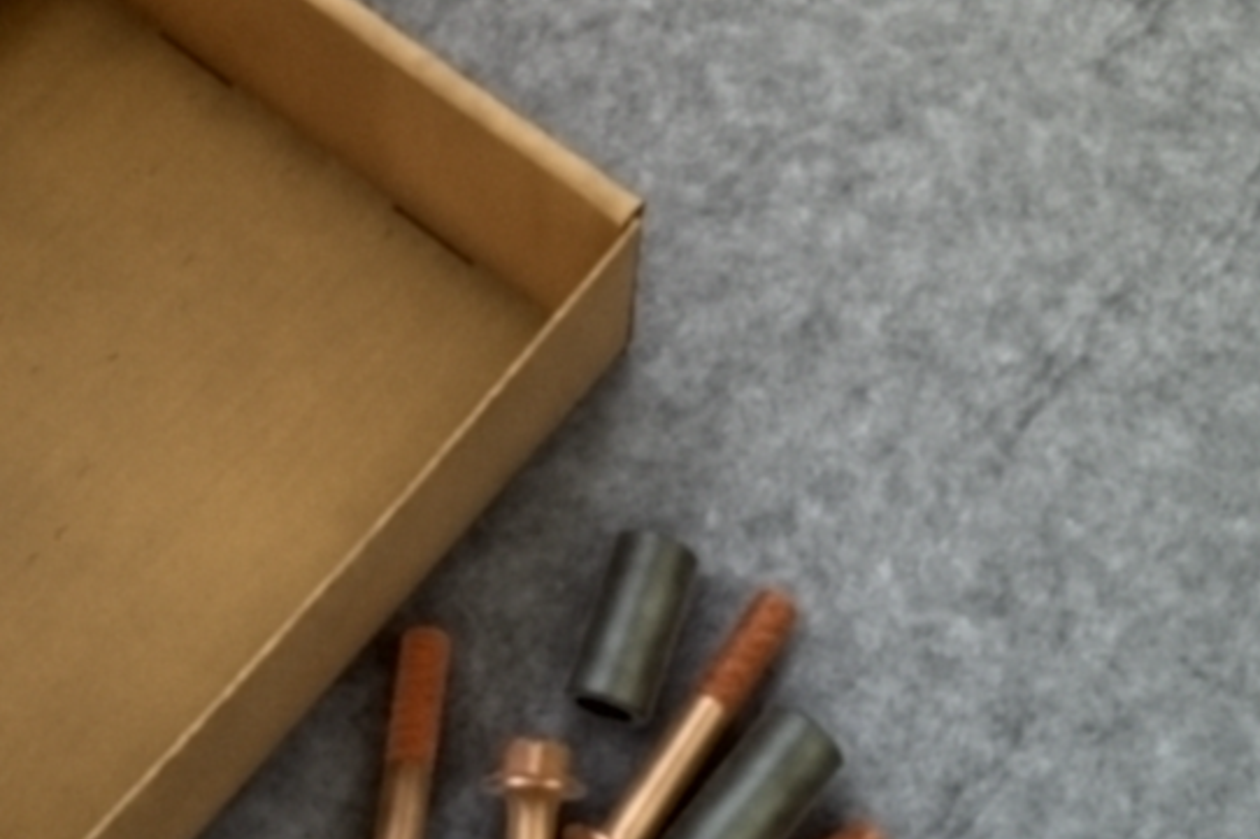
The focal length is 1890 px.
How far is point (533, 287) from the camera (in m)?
0.411
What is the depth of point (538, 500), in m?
0.404
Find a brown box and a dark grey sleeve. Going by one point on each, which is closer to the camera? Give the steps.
Brown box: pixel (33, 214), depth: about 43.0 cm
Dark grey sleeve: pixel (768, 756), depth: about 36.3 cm
Depths: 36.3 < 43.0
Closer to the camera: dark grey sleeve
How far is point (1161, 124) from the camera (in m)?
0.441
